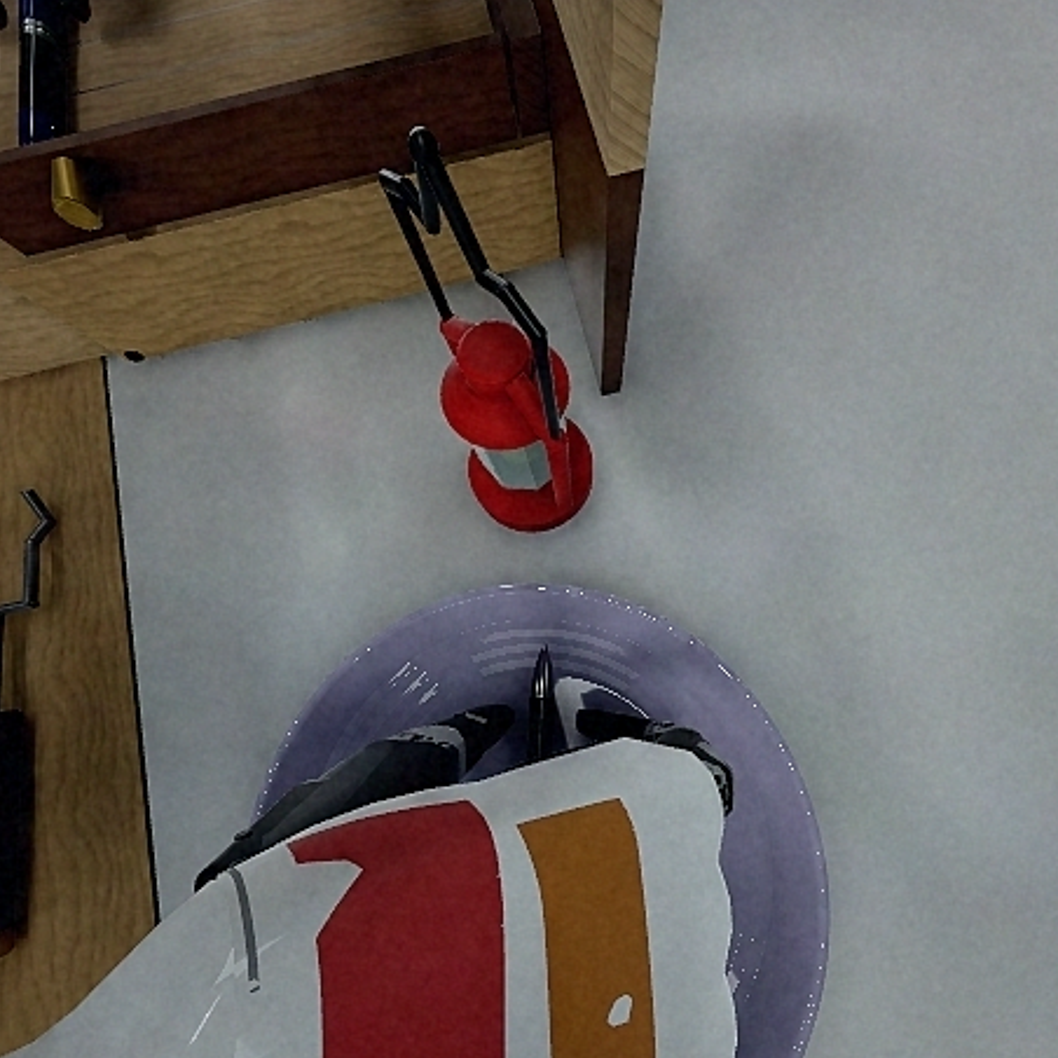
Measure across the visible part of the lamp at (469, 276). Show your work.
Actual size ≈ 13.0 cm
Endpoints: (426, 129), (546, 531)
Size in pixels = sqrt((546 - 426)^2 + (531 - 129)^2) = 420 px
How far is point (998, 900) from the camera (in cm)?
16.6
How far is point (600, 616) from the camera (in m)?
0.17
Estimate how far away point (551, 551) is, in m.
0.20
